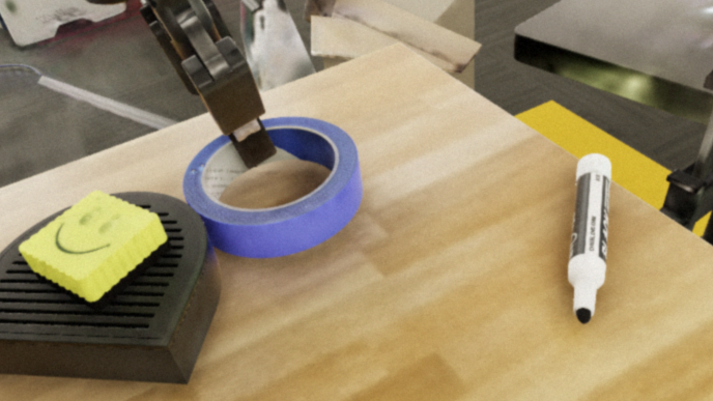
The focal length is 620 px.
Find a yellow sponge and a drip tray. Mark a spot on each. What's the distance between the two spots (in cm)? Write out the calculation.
Yellow sponge: at (95, 271), depth ≈ 28.2 cm
Drip tray: at (33, 349), depth ≈ 28.9 cm
Offset across the image ≈ 4.8 cm
Depth offset = 28.9 - 28.2 = 0.7 cm
Straight-line distance = sqrt(offset across the image^2 + depth offset^2) = sqrt(4.8^2 + 0.7^2) = 4.9 cm
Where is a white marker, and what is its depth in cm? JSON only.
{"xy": [593, 236], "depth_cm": 30.5}
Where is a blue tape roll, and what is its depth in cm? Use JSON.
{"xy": [259, 227], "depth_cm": 32.5}
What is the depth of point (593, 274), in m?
0.291
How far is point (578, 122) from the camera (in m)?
1.670
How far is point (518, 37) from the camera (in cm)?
47.6
